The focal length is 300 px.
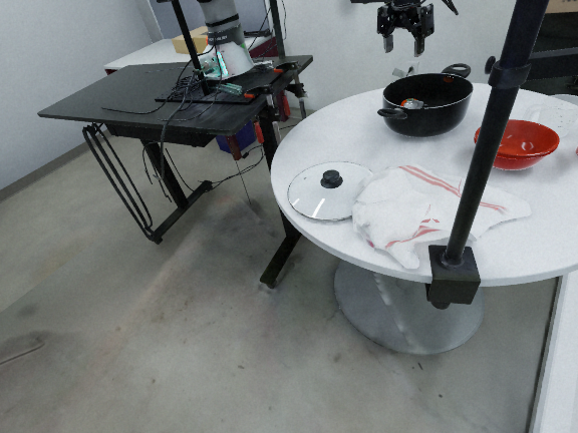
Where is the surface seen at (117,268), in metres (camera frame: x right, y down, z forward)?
(-1.056, 0.315, 1.786)

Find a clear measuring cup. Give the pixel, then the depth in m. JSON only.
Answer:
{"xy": [564, 112], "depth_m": 0.803}

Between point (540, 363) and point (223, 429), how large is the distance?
114.6 cm

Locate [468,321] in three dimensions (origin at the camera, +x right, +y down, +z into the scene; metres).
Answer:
(0.691, 0.408, 1.265)

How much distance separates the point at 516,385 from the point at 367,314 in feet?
1.680

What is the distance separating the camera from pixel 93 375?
1328 mm

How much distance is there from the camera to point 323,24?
2.114 meters

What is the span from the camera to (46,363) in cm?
140.2

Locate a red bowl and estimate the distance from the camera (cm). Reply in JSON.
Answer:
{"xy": [514, 161], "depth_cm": 75.0}

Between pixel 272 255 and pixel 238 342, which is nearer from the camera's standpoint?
pixel 238 342

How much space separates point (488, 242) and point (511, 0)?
5.121ft

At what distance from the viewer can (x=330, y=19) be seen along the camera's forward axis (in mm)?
2067

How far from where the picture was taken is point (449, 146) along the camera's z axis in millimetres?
908

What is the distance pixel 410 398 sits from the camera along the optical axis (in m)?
1.119

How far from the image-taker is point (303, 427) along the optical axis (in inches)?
43.11

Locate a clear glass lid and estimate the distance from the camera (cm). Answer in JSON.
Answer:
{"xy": [320, 185], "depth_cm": 82.6}

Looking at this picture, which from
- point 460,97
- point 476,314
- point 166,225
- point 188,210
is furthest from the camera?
point 188,210

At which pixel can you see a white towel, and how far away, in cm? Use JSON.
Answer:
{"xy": [420, 206], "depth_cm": 70.0}

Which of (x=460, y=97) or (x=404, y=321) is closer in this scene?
(x=460, y=97)

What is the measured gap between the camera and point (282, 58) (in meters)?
1.253

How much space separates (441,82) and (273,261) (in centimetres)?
101.9

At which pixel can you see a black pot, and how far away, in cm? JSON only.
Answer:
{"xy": [460, 91], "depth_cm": 99.2}
